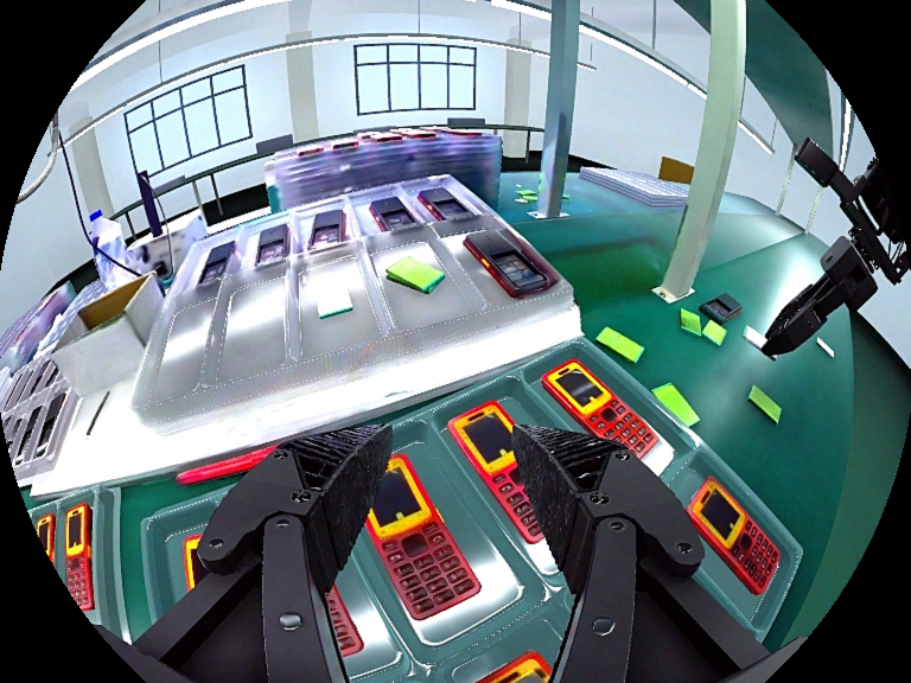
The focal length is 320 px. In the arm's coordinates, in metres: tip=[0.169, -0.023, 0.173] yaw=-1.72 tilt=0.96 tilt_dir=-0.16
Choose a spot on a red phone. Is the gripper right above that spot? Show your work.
Red phone: at (435, 586)
Where the gripper would land: (453, 509)
Gap right in the picture ≈ -0.010 m
Gap up in the picture ≈ -0.059 m
Picture right, in the arm's axes = (cos(yaw), sin(yaw)) = (cos(-1.72), sin(-1.72)) = (-0.149, -0.989)
Picture up, in the arm's axes = (-sin(yaw), cos(yaw)) = (0.989, -0.149)
Move = gap right × picture right + gap up × picture up = -0.010 × (-0.149, -0.989) + (-0.059) × (0.989, -0.149) = (-0.057, 0.019) m
New position = tip + move = (0.169, -0.023) + (-0.057, 0.019) = (0.112, -0.004) m
Distance to move = √((-0.057)² + 0.019²) = 0.060 m
Lined up (within 0.02 m)? 0.060 ≥ 0.02, so no
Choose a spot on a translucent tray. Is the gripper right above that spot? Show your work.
Translucent tray: at (209, 349)
Where the gripper would land: (453, 509)
Gap right in the picture ≈ -0.236 m
Gap up in the picture ≈ 0.102 m
Picture right, in the arm's axes = (cos(yaw), sin(yaw)) = (cos(-1.72), sin(-1.72)) = (-0.149, -0.989)
Picture up, in the arm's axes = (-sin(yaw), cos(yaw)) = (0.989, -0.149)
Move = gap right × picture right + gap up × picture up = -0.236 × (-0.149, -0.989) + 0.102 × (0.989, -0.149) = (0.136, 0.218) m
New position = tip + move = (0.169, -0.023) + (0.136, 0.218) = (0.305, 0.195) m
Distance to move = √(0.136² + 0.218²) = 0.257 m
Lined up (within 0.02 m)? 0.257 ≥ 0.02, so no
